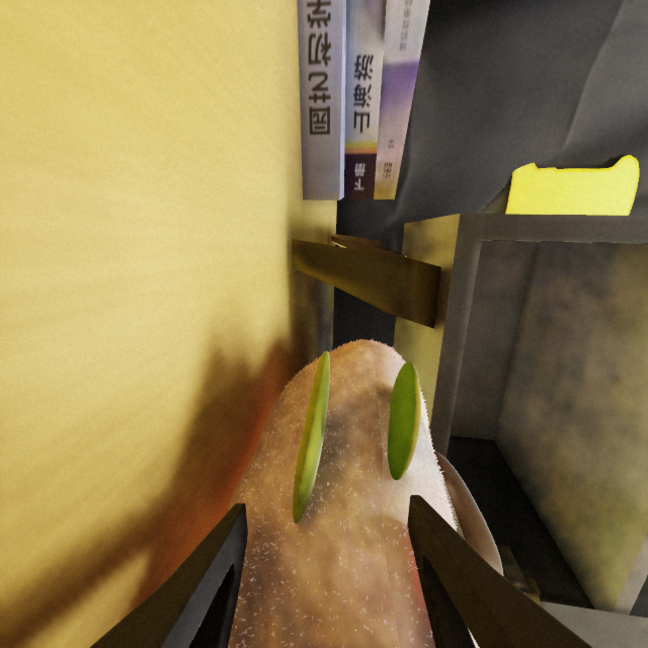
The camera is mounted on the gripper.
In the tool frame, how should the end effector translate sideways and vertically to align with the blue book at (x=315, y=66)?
left 0.7 cm, then up 20.5 cm

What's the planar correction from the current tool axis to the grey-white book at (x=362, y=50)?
right 3.0 cm, then up 22.6 cm

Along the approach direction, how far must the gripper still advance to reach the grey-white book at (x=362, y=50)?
around 22.1 cm

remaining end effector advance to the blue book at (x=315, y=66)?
around 19.8 cm

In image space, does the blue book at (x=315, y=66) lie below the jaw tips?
no

